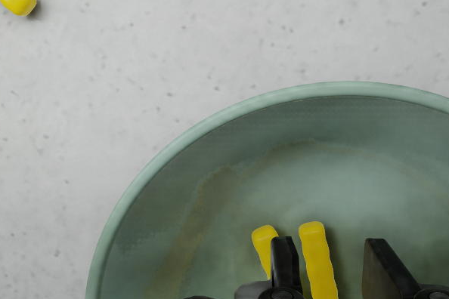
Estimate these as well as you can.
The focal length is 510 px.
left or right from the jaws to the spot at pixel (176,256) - left
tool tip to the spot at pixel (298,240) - 7.1 centimetres
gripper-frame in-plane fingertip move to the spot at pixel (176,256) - left 5.5 centimetres, then down 1.9 centimetres
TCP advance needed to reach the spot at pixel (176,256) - 4.3 centimetres
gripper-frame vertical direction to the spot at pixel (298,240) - down
